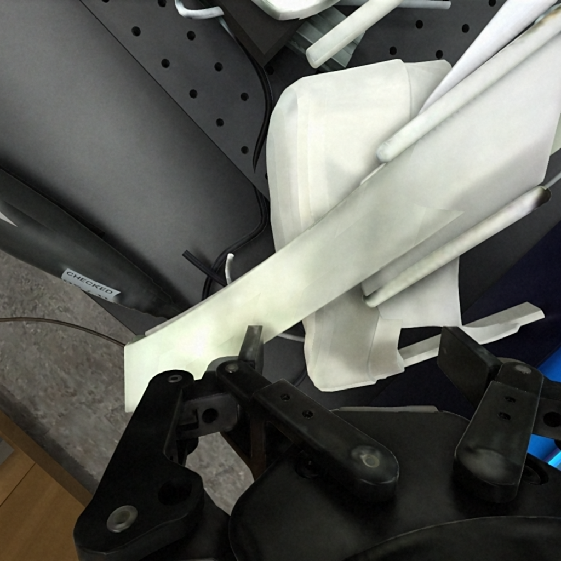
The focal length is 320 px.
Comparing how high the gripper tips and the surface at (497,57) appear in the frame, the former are lower.
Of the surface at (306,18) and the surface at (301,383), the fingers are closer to the surface at (301,383).
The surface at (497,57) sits 14.4 cm from the gripper's fingertips.
